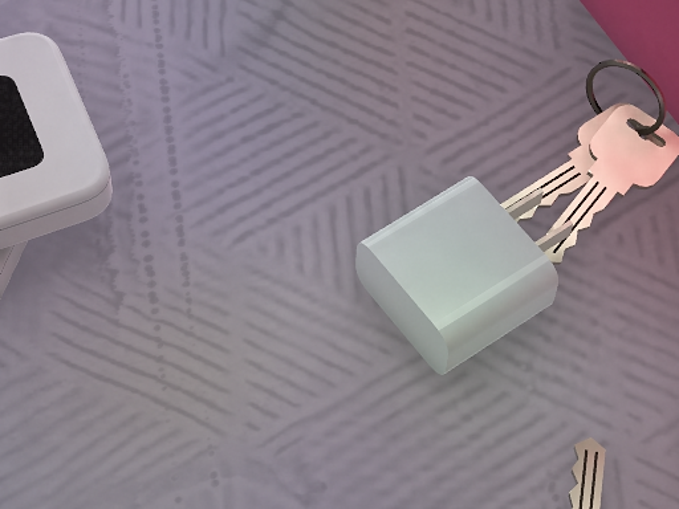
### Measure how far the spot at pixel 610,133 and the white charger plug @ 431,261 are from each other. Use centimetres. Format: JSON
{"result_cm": 7.6}

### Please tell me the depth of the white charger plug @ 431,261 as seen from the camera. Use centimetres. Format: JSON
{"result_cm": 46.8}

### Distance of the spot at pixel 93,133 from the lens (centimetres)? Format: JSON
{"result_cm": 47.9}

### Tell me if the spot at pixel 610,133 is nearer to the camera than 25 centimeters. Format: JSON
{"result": false}

